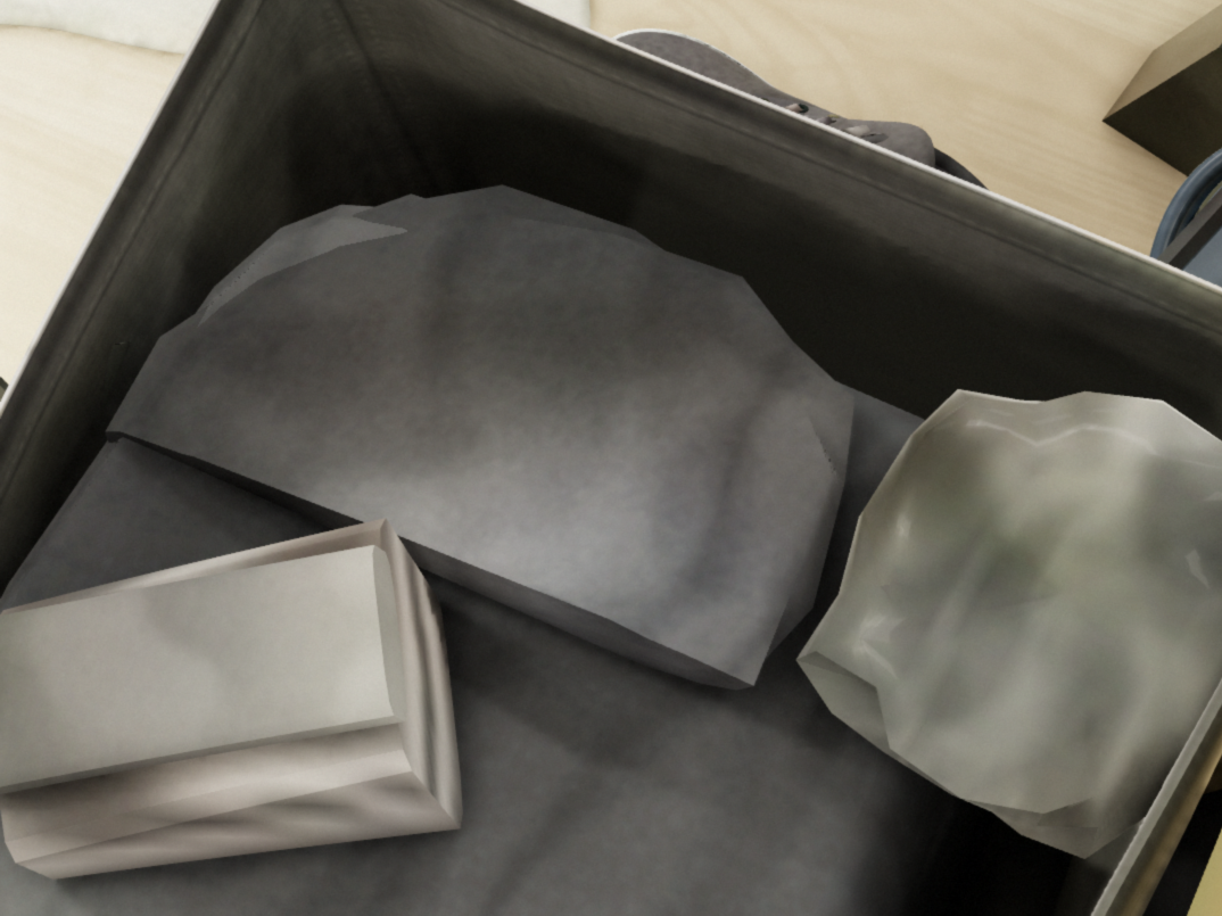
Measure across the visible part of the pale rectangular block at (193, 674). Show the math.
Physical size ≈ 4.1 cm
Endpoints: (177, 581), (208, 755)
Size in the image = √((208 − 177)² + (755 − 581)²) = 177 px
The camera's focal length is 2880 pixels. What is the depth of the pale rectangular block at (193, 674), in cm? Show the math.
Depth = focal length × physical size / size in the image = 2880 × 4.1 / 177 = 66.7 cm
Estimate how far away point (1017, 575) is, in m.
0.675
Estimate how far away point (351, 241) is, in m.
0.756
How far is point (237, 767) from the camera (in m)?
0.652
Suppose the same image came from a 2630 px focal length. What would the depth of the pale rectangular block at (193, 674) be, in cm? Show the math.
Depth = focal length × physical size / size in the image = 2630 × 4.1 / 177 = 60.9 cm
